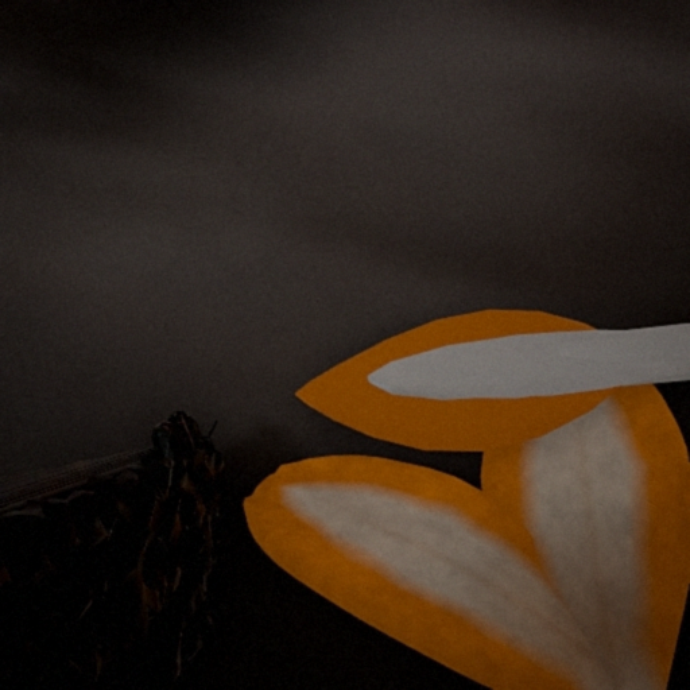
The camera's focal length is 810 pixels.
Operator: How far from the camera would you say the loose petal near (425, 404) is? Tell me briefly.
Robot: 9.5cm or so.
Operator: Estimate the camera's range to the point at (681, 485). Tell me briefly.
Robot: The camera is 8.1cm from the point at (681, 485).
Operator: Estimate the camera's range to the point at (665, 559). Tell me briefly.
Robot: The point at (665, 559) sits about 7.8cm away.
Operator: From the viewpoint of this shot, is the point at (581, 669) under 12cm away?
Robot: Yes.
